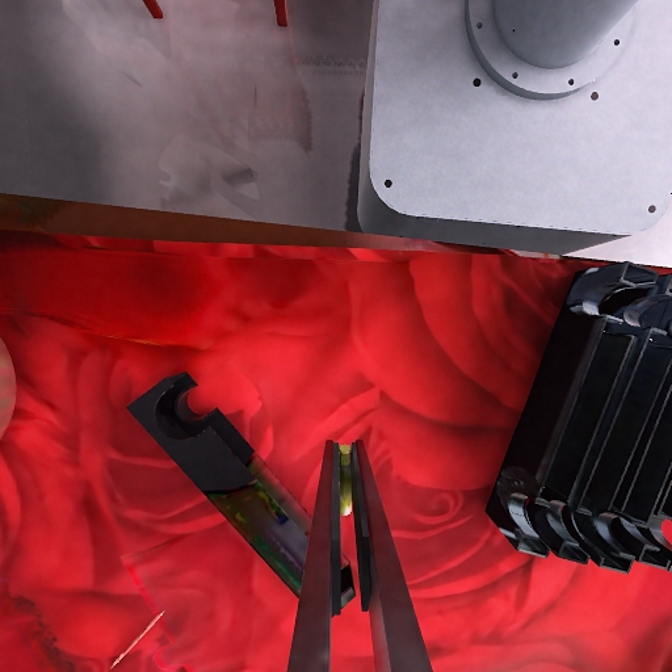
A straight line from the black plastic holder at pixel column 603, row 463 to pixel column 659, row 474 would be 3 centimetres long.
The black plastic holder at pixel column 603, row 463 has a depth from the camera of 15 centimetres.
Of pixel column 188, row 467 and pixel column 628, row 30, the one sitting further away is pixel column 628, row 30.
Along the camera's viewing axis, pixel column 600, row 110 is 34 centimetres out.
